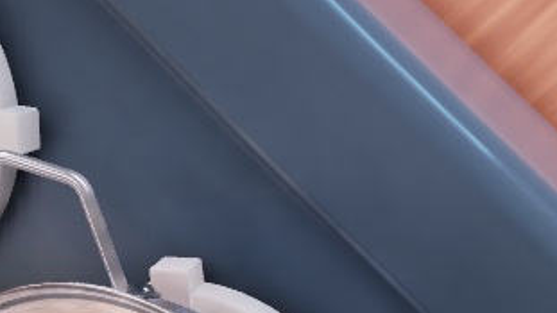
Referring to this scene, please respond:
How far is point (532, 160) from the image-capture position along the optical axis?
0.177 metres

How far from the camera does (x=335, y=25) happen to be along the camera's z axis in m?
0.174

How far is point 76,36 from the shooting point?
0.198 meters

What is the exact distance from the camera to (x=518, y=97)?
0.204 meters

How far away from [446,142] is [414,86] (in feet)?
0.039

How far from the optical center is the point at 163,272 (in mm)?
196

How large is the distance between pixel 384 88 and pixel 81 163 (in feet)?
0.237

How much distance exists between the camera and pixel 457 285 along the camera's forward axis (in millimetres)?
175

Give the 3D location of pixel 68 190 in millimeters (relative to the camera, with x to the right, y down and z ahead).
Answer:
(-46, 8, 209)

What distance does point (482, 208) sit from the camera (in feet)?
0.558

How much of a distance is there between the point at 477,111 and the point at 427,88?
1.2 centimetres

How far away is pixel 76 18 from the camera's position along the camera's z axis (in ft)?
0.648

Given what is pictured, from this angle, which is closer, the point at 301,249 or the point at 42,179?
the point at 301,249

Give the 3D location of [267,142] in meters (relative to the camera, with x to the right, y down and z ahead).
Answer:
(-0.002, -0.003, 0.183)

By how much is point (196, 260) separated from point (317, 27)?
5.8 centimetres

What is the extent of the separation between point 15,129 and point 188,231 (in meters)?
0.043

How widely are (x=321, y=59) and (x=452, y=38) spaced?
0.042 metres

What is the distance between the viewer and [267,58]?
7.05 inches

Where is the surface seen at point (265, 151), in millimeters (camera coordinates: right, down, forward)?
(-2, -1, 184)
